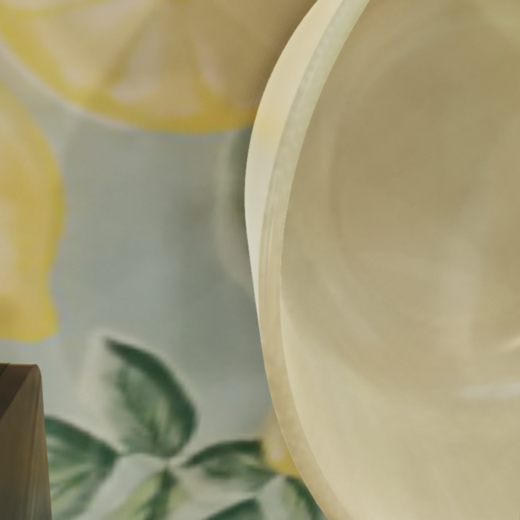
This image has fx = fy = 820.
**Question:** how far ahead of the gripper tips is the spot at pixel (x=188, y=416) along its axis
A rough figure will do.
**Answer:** 4 inches

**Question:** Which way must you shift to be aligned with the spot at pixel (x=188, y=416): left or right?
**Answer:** left

